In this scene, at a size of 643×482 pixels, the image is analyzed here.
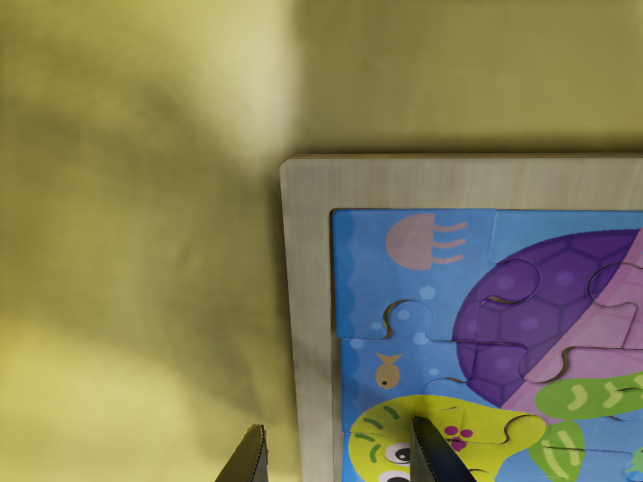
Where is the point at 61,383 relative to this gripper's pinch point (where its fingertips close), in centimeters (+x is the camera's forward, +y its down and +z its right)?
(1.0, -1.0, -7.5)

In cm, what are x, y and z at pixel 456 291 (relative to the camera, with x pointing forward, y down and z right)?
(7.6, 1.0, 2.7)

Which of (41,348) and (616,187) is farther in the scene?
(41,348)

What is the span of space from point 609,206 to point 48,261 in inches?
4.49

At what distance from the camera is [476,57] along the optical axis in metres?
0.063

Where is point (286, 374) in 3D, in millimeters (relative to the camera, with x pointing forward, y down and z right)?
(96, 33, -9)

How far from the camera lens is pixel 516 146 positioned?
0.068 meters

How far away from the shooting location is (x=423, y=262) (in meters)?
0.074

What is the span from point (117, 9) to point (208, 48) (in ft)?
0.052

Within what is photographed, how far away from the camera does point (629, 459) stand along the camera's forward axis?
0.091 m

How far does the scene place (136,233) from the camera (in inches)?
3.25

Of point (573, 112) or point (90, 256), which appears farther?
point (90, 256)

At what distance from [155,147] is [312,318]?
0.152 ft

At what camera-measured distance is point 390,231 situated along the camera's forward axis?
0.235ft

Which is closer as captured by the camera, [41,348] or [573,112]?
[573,112]

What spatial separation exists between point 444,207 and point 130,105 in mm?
60

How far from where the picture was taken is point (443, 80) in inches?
2.54

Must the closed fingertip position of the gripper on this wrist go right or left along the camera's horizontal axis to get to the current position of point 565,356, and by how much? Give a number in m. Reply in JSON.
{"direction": "right", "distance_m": 0.048}

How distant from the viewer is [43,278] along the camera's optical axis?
0.090 m

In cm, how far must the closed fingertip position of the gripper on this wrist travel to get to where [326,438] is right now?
0.4

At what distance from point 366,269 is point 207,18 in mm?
52

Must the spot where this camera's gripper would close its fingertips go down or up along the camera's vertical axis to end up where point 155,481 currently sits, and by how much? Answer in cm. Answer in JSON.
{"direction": "down", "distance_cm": 2.7}

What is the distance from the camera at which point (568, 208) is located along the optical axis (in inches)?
2.63

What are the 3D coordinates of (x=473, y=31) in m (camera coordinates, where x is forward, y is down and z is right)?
(0.061, -0.033, 0.024)

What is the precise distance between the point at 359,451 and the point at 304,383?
2.6cm
